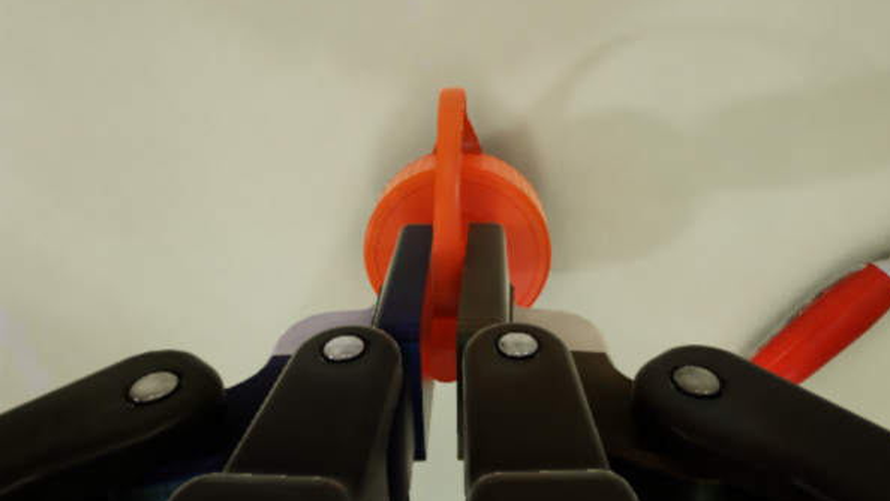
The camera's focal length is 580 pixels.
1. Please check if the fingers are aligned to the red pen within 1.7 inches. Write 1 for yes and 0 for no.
0
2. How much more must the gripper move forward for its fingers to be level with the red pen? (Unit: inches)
1.1
